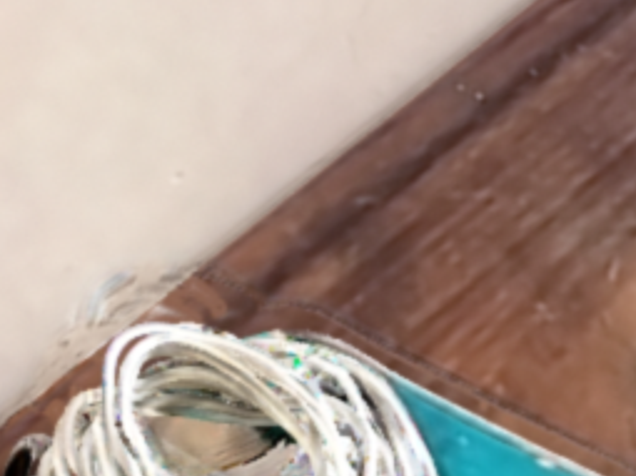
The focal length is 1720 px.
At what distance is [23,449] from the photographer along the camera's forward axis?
0.495 metres

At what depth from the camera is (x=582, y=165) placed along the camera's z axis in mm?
616

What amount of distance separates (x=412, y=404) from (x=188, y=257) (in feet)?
0.385

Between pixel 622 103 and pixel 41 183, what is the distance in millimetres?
231

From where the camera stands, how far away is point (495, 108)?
64.5 centimetres

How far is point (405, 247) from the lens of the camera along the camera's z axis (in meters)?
0.591

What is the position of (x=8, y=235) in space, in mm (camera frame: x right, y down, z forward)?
(-93, -1, 524)

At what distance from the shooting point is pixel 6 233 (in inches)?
20.57

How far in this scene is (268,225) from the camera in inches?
23.87

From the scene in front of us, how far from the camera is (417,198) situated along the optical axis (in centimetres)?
61.0

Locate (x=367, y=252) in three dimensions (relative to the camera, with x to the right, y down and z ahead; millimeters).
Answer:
(17, 5, 591)

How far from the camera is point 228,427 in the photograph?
1.722 ft

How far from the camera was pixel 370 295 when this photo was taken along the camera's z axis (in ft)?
1.888

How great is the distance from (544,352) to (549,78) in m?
0.146

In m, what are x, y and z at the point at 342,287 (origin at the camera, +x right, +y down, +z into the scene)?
(0.008, 0.017, 0.579)
